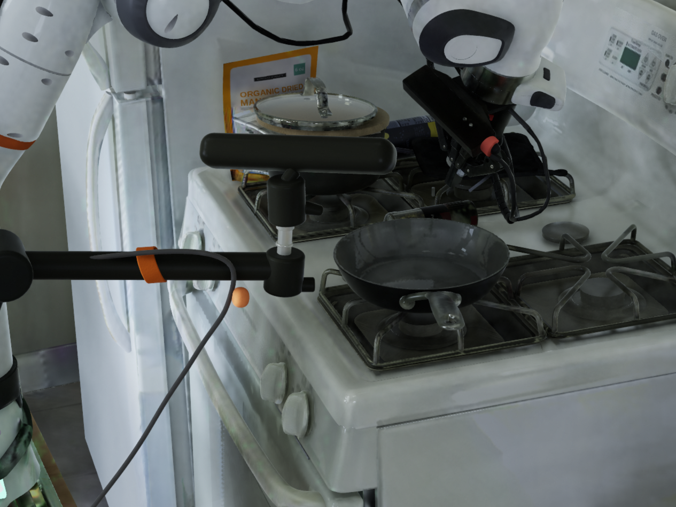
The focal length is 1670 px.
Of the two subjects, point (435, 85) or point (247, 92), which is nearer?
point (435, 85)

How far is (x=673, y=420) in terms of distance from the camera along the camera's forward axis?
1933 millimetres

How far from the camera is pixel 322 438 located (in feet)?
6.103

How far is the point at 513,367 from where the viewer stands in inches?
72.46

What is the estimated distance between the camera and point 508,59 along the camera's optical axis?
6.517 ft

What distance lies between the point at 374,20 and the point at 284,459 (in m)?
0.786

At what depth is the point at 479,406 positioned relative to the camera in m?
1.840

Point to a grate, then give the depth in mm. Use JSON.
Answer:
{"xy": [612, 244], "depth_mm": 2088}

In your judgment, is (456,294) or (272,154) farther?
(456,294)

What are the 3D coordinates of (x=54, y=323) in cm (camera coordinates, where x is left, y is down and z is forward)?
(63.4, 15.7, 374.3)

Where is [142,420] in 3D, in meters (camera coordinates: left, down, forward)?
(0.310, 0.264, 2.649)

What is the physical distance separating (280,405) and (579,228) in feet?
1.613

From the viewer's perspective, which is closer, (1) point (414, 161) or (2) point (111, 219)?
(1) point (414, 161)

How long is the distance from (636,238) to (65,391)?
6.231ft

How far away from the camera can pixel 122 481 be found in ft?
9.790

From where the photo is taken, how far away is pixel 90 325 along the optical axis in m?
3.126

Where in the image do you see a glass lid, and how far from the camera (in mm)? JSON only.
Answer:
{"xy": [308, 102], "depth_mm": 2267}

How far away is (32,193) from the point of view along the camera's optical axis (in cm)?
361.1

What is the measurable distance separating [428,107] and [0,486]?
2.199 ft

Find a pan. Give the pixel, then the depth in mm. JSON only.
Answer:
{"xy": [398, 249], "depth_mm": 2050}
